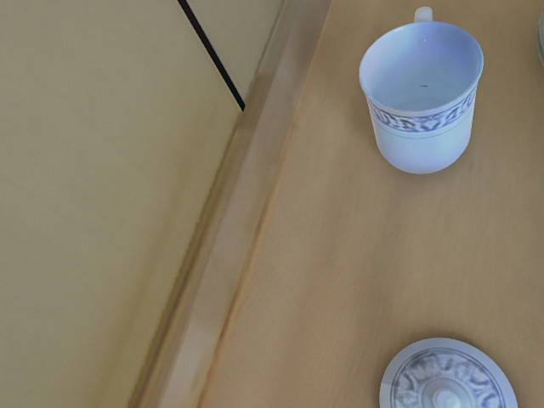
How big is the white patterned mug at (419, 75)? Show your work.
Physical size ≈ 12.4 cm
Endpoints: (402, 169), (431, 10)
Apparent size = √((431 − 402)² + (169 − 10)²) = 162 px
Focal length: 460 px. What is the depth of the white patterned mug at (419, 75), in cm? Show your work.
Distance from the camera = focal length × physical size / apparent size = 460 × 12.4 / 162 = 35.2 cm
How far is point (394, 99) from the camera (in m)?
0.408
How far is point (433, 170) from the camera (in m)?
0.382
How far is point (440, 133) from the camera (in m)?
0.336
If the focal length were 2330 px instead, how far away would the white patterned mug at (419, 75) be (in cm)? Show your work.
Distance from the camera = focal length × physical size / apparent size = 2330 × 12.4 / 162 = 178.3 cm
